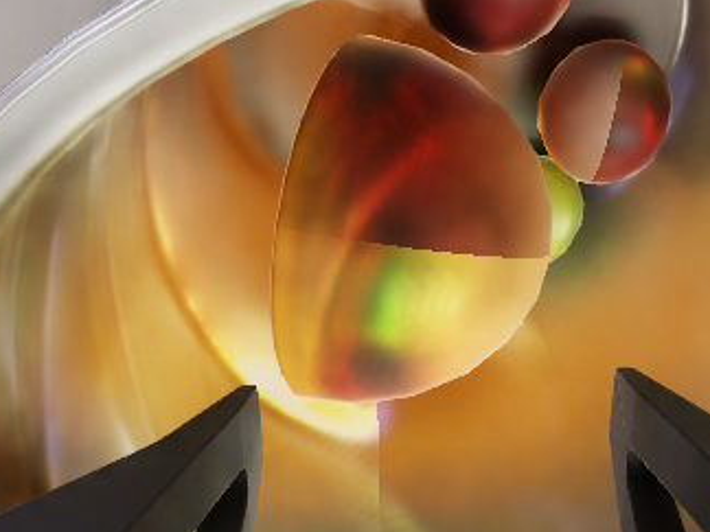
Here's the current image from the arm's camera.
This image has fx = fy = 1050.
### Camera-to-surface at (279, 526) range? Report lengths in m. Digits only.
0.212

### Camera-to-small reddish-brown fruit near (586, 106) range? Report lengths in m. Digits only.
0.204

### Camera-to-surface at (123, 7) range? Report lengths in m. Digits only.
0.091

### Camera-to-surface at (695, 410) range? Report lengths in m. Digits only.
0.138

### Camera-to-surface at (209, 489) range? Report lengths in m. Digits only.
0.140

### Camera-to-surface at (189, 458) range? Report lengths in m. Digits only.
0.132

